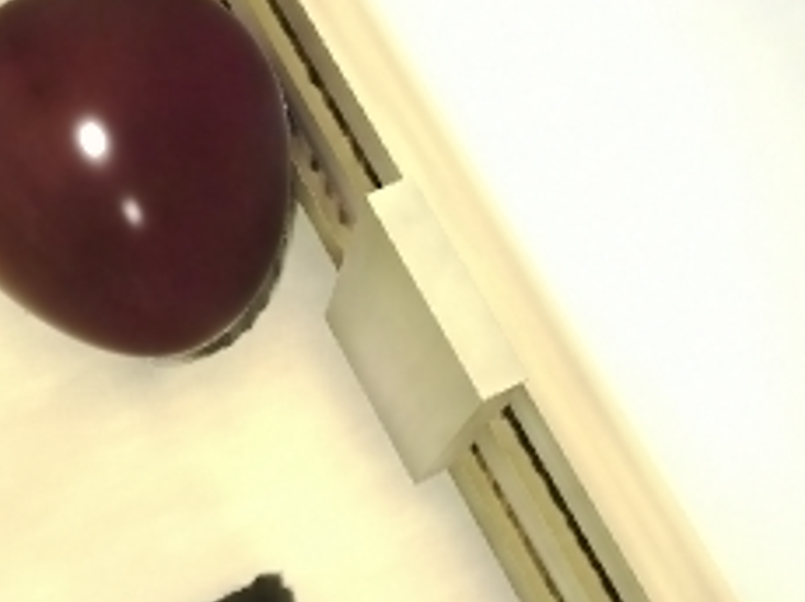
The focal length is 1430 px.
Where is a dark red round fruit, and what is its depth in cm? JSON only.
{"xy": [103, 232], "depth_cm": 17.9}
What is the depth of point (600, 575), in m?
0.181
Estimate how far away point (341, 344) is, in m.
0.220
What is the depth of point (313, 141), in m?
0.210
